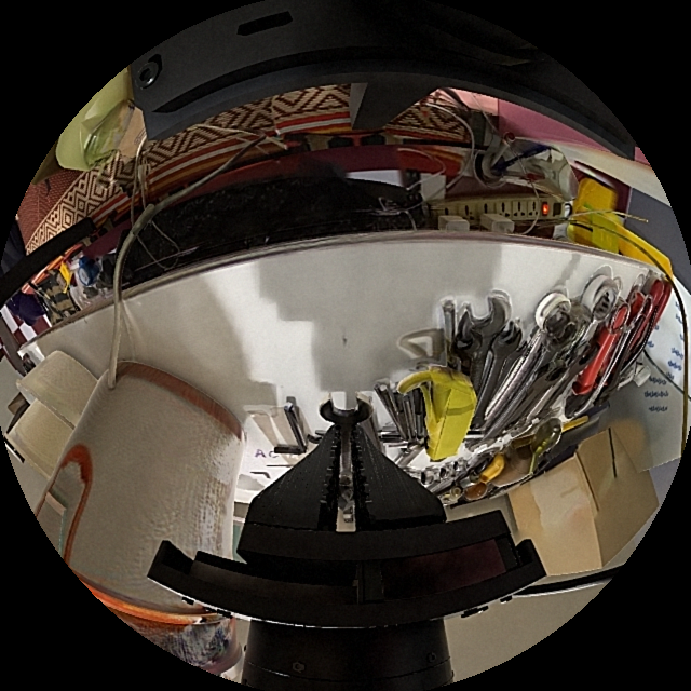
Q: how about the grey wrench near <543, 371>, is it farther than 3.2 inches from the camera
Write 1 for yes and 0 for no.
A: 1
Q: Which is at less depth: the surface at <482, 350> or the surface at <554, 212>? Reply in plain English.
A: Should be the surface at <482, 350>.
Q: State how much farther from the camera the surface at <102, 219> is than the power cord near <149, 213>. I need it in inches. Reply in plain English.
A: Estimated 7.3 inches.
